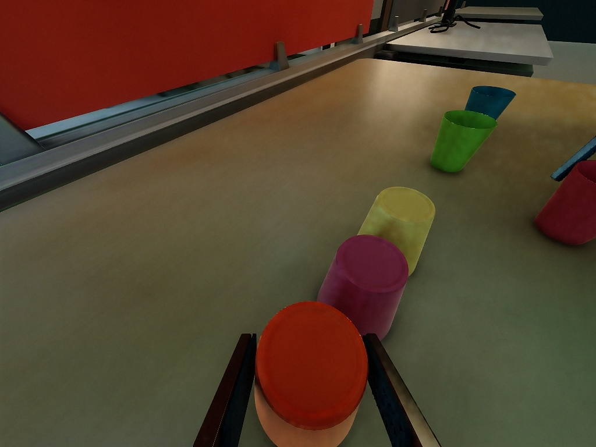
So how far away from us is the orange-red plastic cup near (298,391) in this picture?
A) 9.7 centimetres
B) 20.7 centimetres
A
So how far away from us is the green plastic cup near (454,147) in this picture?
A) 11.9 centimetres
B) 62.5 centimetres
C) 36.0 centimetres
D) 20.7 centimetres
C
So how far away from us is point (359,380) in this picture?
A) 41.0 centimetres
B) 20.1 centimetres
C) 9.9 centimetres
C
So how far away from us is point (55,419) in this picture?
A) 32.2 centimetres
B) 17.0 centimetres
B
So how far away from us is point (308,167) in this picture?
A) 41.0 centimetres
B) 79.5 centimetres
A
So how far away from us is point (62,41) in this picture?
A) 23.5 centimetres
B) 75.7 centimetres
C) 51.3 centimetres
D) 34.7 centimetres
D
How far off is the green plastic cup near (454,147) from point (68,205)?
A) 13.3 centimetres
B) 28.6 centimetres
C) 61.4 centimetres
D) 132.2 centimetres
C
